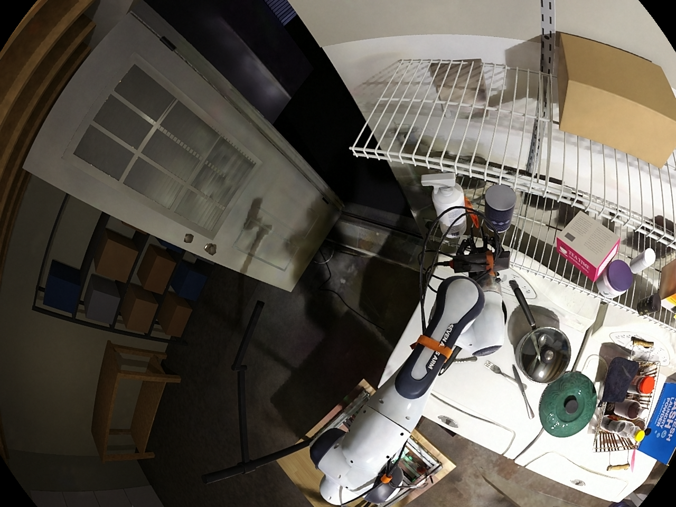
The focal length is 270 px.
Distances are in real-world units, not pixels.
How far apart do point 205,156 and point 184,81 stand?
403 mm

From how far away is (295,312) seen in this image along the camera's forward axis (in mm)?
2353

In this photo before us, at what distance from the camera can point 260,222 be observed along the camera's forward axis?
1.662 meters

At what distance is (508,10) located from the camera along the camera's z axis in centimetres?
28.9

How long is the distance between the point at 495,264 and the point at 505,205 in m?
0.162

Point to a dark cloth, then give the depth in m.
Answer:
(612, 390), 0.473 m

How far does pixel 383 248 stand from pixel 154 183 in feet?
5.152

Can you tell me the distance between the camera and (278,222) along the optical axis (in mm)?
1779

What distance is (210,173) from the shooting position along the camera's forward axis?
1.260m

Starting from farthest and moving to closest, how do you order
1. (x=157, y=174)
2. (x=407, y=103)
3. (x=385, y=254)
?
1. (x=385, y=254)
2. (x=157, y=174)
3. (x=407, y=103)

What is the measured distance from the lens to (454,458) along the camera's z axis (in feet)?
4.503

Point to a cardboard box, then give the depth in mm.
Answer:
(592, 94), 215 mm

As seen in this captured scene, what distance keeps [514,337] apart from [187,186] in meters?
1.582

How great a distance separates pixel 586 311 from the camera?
0.645 m

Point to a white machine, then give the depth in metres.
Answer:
(491, 434), 0.743 metres

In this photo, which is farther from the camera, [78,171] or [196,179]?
[196,179]

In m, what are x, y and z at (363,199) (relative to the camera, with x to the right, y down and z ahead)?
(0.208, -0.444, 2.208)

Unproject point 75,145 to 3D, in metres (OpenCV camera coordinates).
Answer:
(-1.074, -0.442, 0.672)

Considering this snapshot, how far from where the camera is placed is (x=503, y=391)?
2.485ft

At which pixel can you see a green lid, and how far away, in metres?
[574,398], 0.589 metres

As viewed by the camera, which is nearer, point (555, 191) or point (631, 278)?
point (555, 191)

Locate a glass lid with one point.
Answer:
(544,356)
